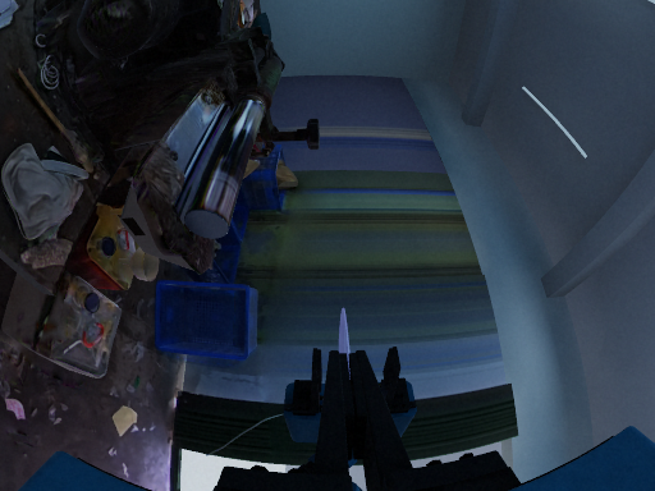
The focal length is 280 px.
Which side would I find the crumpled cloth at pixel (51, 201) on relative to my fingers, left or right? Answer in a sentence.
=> To bring the tool in line with the crumpled cloth at pixel (51, 201), nudge it left.
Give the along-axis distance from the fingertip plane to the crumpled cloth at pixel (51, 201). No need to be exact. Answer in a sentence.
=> The approach depth from the fingertips to the crumpled cloth at pixel (51, 201) is about 0.10 metres.
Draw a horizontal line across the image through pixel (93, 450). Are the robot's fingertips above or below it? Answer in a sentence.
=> In the image, the robot's fingertips are above pixel (93, 450).
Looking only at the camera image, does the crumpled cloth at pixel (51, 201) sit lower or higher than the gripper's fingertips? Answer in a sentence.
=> In the camera image, the crumpled cloth at pixel (51, 201) appears higher than the gripper's fingertips.
